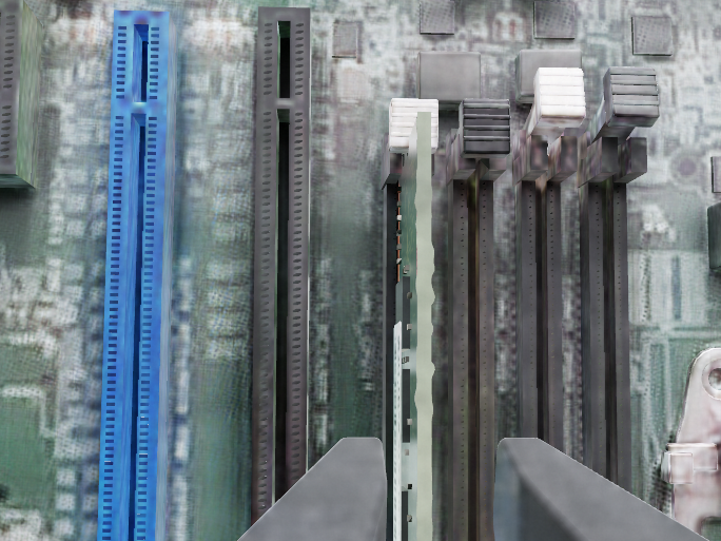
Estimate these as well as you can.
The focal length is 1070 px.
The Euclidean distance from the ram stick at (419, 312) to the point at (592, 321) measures 0.040 meters.
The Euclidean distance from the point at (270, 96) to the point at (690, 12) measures 0.068 meters.
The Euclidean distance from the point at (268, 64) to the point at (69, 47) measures 0.032 meters.
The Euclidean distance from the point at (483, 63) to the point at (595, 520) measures 0.095 meters.
